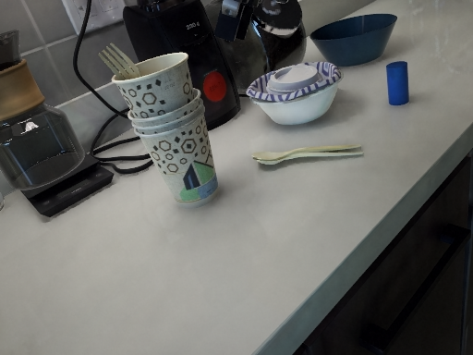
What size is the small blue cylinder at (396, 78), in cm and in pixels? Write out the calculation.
Actual size ~ 6.4 cm
Opposite edges: (396, 61), (398, 105)
Size in pixels = sqrt((398 - 396)**2 + (105 - 61)**2) = 44 px
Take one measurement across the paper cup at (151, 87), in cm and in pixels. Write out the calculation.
Actual size ~ 7.6 cm
Opposite edges: (123, 97), (190, 75)
Size in pixels = sqrt((190 - 123)**2 + (97 - 75)**2) = 71 px
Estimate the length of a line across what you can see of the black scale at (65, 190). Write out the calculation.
Actual size ~ 11.8 cm
Opposite edges: (33, 205), (100, 166)
Size in pixels = sqrt((100 - 33)**2 + (205 - 166)**2) = 78 px
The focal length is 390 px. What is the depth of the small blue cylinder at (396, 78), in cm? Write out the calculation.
Distance from the camera = focal length * actual size / size in pixels = 390 * 6.4 / 44 = 56.7 cm
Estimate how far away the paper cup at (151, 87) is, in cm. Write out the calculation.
Distance from the camera = focal length * actual size / size in pixels = 390 * 7.6 / 71 = 41.7 cm
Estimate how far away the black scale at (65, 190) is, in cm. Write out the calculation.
Distance from the camera = focal length * actual size / size in pixels = 390 * 11.8 / 78 = 59.0 cm
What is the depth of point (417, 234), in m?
0.45
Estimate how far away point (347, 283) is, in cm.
36.9
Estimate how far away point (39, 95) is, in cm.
60.0
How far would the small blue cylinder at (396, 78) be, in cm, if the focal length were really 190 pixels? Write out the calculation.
Distance from the camera = focal length * actual size / size in pixels = 190 * 6.4 / 44 = 27.6 cm
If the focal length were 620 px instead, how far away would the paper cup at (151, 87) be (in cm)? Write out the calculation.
Distance from the camera = focal length * actual size / size in pixels = 620 * 7.6 / 71 = 66.4 cm
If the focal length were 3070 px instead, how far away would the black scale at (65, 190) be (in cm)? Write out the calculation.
Distance from the camera = focal length * actual size / size in pixels = 3070 * 11.8 / 78 = 464.4 cm
